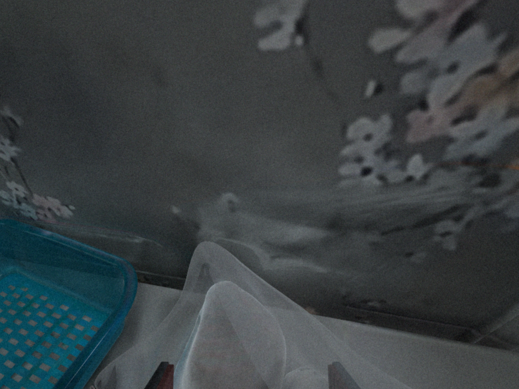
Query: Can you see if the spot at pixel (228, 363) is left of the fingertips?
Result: yes
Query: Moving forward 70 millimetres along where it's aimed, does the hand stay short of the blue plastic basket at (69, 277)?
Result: yes
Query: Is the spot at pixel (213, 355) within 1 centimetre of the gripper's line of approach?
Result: no
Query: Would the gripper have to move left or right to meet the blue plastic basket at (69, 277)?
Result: left
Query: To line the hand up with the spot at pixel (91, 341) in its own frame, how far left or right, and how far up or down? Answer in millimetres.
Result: left: 125 millimetres, down: 15 millimetres
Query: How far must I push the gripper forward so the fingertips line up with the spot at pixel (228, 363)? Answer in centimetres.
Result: 1.2 centimetres
